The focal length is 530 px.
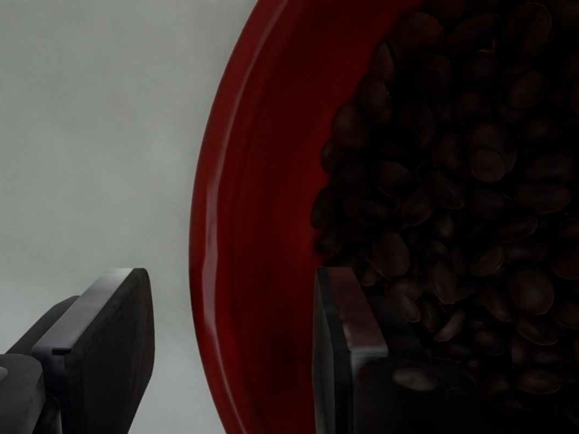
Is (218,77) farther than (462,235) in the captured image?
Yes

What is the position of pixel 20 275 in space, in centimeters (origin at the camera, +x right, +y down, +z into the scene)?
(-9.7, 2.1, 18.8)

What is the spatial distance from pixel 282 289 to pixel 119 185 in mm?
84

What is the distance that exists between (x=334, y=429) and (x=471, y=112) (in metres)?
0.066

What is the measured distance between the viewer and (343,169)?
0.375 feet

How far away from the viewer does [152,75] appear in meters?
0.158

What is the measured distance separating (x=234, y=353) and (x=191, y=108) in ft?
0.287

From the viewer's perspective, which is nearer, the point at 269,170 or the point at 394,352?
the point at 394,352

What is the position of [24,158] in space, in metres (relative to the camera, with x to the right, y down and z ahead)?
(-0.090, -0.020, 0.176)

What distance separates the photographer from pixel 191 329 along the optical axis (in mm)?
176

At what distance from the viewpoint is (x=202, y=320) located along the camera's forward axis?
0.303ft

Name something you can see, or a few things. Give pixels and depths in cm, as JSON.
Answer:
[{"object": "red bowl", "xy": [339, 28], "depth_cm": 9.2}, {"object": "coffee bean", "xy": [444, 152], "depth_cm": 10.5}]

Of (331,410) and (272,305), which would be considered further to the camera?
(272,305)

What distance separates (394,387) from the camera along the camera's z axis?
2.20 inches

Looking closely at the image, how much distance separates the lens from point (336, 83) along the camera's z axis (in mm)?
104

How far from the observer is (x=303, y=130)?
0.104m

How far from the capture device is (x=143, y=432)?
0.627ft

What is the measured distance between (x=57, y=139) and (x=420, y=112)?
0.122 metres
